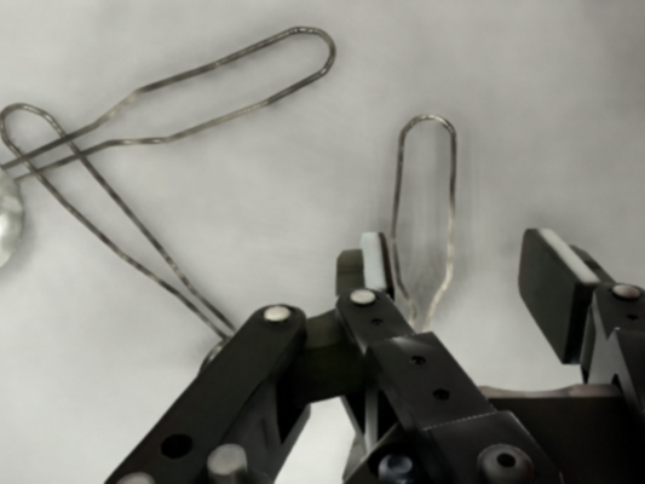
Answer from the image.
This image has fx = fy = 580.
1. Which is nearest the camera out of the small metal utensil at [453, 196] and the point at [236, 9]?
the point at [236, 9]
2. If I'm looking through this camera, how far away is the small steel ladle at [200, 313]?
8.1 inches
3. Find the depth of the point at [525, 33].
6.2 inches
